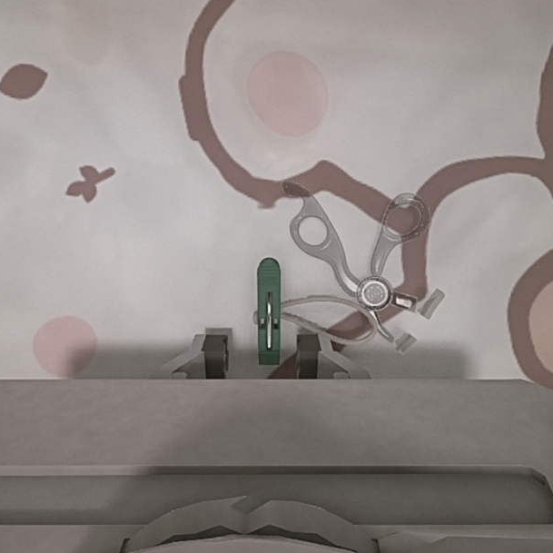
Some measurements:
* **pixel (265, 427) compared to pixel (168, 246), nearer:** pixel (265, 427)
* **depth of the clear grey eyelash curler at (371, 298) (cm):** 19
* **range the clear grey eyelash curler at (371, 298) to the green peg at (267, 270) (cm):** 5
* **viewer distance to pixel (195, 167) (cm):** 20
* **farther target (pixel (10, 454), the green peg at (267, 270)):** green peg at (267, 270)
